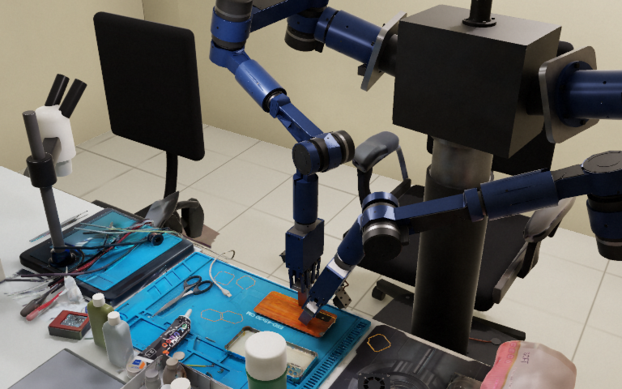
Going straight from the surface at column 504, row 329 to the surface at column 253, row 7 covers 1.57 m.
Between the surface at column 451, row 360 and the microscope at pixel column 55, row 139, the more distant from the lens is the microscope at pixel column 55, row 139.
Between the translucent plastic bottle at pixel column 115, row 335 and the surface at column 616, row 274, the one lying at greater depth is the surface at column 616, row 274.
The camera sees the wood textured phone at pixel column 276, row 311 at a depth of 1.36 m.
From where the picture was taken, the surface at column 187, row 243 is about 1.56 m away.
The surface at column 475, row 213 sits 1.02 m from the camera.
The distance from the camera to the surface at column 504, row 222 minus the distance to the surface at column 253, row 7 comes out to 0.91 m.
